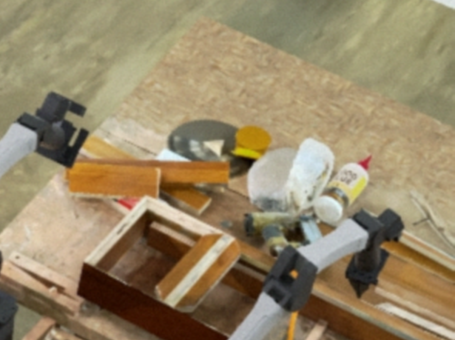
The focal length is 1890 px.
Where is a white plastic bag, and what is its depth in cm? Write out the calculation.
Position in the image: (309, 186)
Edges: (293, 210), (323, 143)
Apparent size = sqrt((323 - 293)^2 + (210 - 143)^2) = 73 px
Physical size: about 18.9 cm
Distance from the camera = focal length * physical size / apparent size = 1890 * 18.9 / 73 = 489.3 cm
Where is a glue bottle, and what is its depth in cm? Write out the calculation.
Position in the image: (350, 173)
Edges: (329, 183), (352, 201)
Apparent size = sqrt((352 - 329)^2 + (201 - 183)^2) = 29 px
Physical size: about 7.4 cm
Distance from the camera = focal length * physical size / apparent size = 1890 * 7.4 / 29 = 482.3 cm
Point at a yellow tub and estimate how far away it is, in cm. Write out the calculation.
Position in the image: (256, 142)
Edges: (251, 163), (254, 126)
Apparent size = sqrt((254 - 251)^2 + (163 - 126)^2) = 37 px
Physical size: about 10.1 cm
Distance from the camera = focal length * physical size / apparent size = 1890 * 10.1 / 37 = 515.9 cm
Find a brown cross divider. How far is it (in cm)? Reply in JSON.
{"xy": [198, 260], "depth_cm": 451.1}
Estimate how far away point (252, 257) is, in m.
4.540
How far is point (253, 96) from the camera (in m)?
5.131
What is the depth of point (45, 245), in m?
4.680
